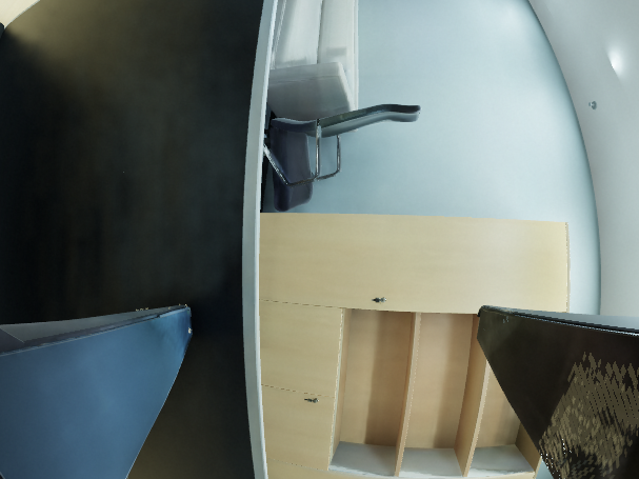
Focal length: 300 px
Going by depth from the camera, is the surface at 332,76 the nearer one relative to the surface at 243,472? (Y/N)
=> N
I'd like to know how much farther the surface at 517,240 is than the surface at 122,71 from where the camera is. Use millimeters. Tell me briefly.
=> The gap is 1232 mm.
How far into the scene is the surface at 223,411, counting from the camera in millimeters? Tell me briefly.
=> Roughly 85 mm from the viewpoint.
Report the depth value at the surface at 422,292. Use millimeters. Tell me briefly.
=> Estimated at 1402 mm.
Estimate how far from the lens the surface at 260,138 is. Use millimeters. Tell me briefly.
=> Around 83 mm.
Could you work out the distance between the surface at 260,138 and the surface at 122,71 in millimeters? Tell me briefly.
=> It's about 67 mm.
